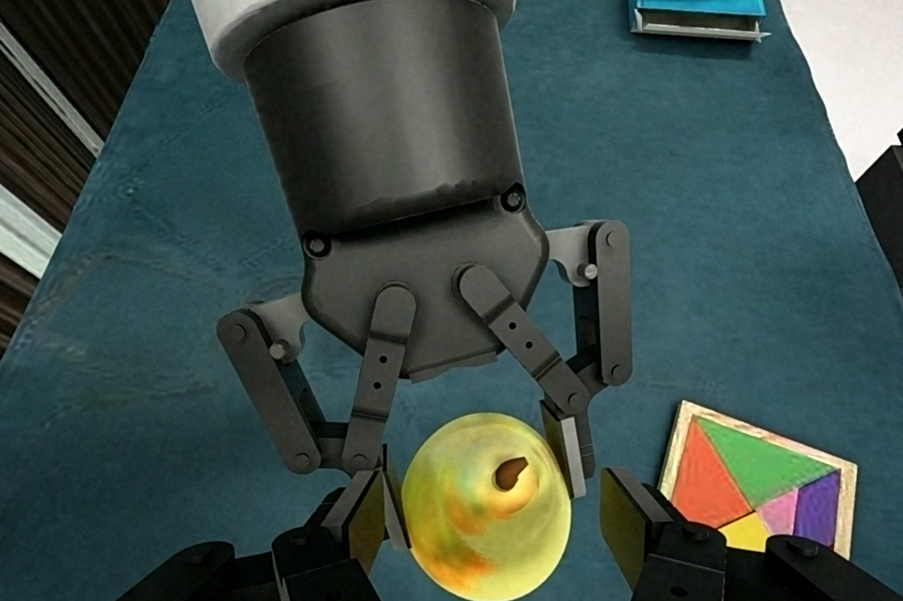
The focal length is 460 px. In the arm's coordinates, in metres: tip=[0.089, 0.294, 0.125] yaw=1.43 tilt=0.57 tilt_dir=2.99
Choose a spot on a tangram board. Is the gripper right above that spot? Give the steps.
Tangram board: at (667, 483)
Going straight down, the gripper lands at: (486, 523)
Gap right in the picture ≈ 0.125 m
Gap up in the picture ≈ 0.032 m
Picture right, in the arm's axes = (cos(yaw), sin(yaw)) = (cos(1.43), sin(1.43)) = (0.140, 0.990)
Picture up, in the arm's axes = (-sin(yaw), cos(yaw)) = (-0.990, 0.140)
Move = gap right × picture right + gap up × picture up = 0.125 × (0.140, 0.990) + 0.032 × (-0.990, 0.140) = (-0.014, 0.128) m
Target = tip + move = (0.089, 0.294) + (-0.014, 0.128) = (0.075, 0.422) m
Distance to move = √((-0.014)² + 0.128²) = 0.129 m
Lined up (within 0.02 m)? 0.129 ≥ 0.02, so no
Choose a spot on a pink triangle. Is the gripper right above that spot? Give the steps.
Pink triangle: at (775, 514)
Going straight down, the gripper lands at: (486, 523)
Gap right in the picture ≈ 0.191 m
Gap up in the picture ≈ 0.011 m
Picture right, in the arm's axes = (cos(yaw), sin(yaw)) = (cos(1.43), sin(1.43)) = (0.140, 0.990)
Picture up, in the arm's axes = (-sin(yaw), cos(yaw)) = (-0.990, 0.140)
Move = gap right × picture right + gap up × picture up = 0.191 × (0.140, 0.990) + 0.011 × (-0.990, 0.140) = (0.016, 0.191) m
Target = tip + move = (0.089, 0.294) + (0.016, 0.191) = (0.105, 0.485) m
Distance to move = √(0.016² + 0.191²) = 0.192 m
Lined up (within 0.02 m)? 0.192 ≥ 0.02, so no
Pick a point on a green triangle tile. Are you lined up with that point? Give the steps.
Green triangle tile: at (750, 458)
Going straight down, the gripper lands at: (486, 523)
Gap right in the picture ≈ 0.184 m
Gap up in the picture ≈ 0.047 m
Picture right, in the arm's axes = (cos(yaw), sin(yaw)) = (cos(1.43), sin(1.43)) = (0.140, 0.990)
Picture up, in the arm's axes = (-sin(yaw), cos(yaw)) = (-0.990, 0.140)
Move = gap right × picture right + gap up × picture up = 0.184 × (0.140, 0.990) + 0.047 × (-0.990, 0.140) = (-0.021, 0.189) m
Target = tip + move = (0.089, 0.294) + (-0.021, 0.189) = (0.068, 0.483) m
Distance to move = √((-0.021)² + 0.189²) = 0.190 m
Lined up (within 0.02 m)? 0.190 ≥ 0.02, so no
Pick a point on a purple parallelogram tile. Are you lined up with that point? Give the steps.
Purple parallelogram tile: at (816, 518)
Going straight down, the gripper lands at: (486, 523)
Gap right in the picture ≈ 0.217 m
Gap up in the picture ≈ 0.009 m
Picture right, in the arm's axes = (cos(yaw), sin(yaw)) = (cos(1.43), sin(1.43)) = (0.140, 0.990)
Picture up, in the arm's axes = (-sin(yaw), cos(yaw)) = (-0.990, 0.140)
Move = gap right × picture right + gap up × picture up = 0.217 × (0.140, 0.990) + 0.009 × (-0.990, 0.140) = (0.021, 0.216) m
Target = tip + move = (0.089, 0.294) + (0.021, 0.216) = (0.110, 0.510) m
Distance to move = √(0.021² + 0.216²) = 0.217 m
Lined up (within 0.02 m)? 0.217 ≥ 0.02, so no
